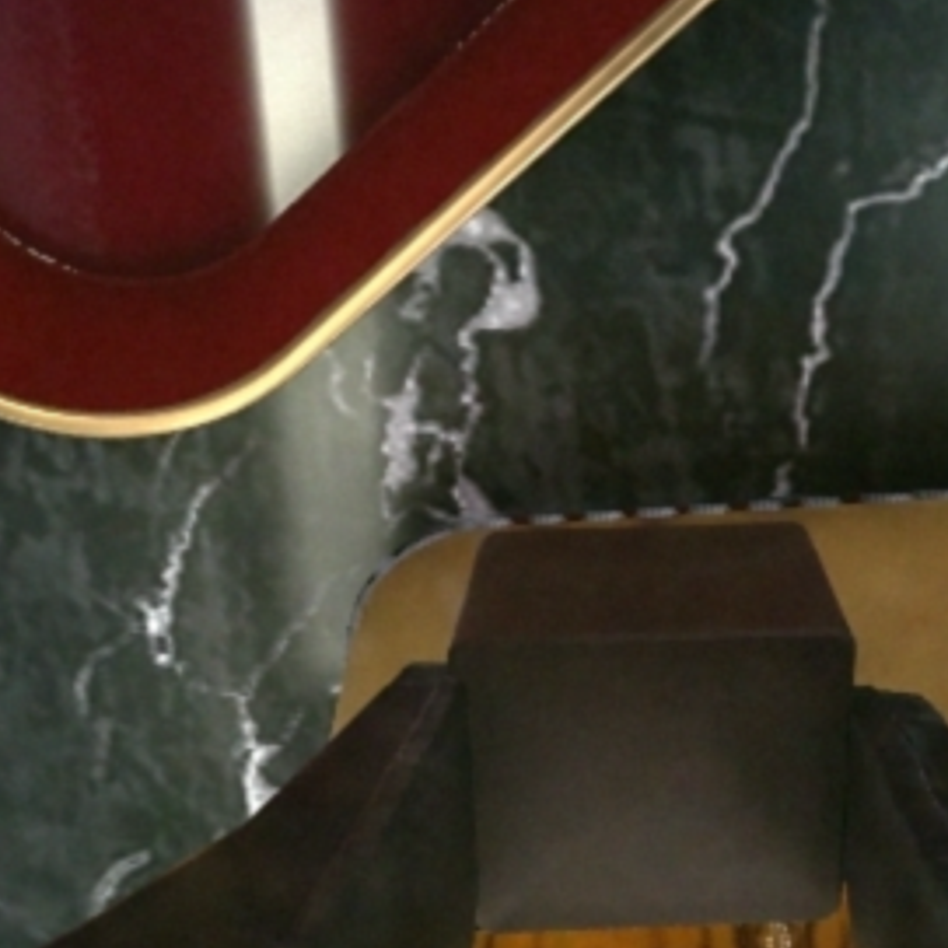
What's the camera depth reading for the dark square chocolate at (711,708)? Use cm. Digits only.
14.3

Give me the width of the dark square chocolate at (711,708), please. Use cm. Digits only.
2.6

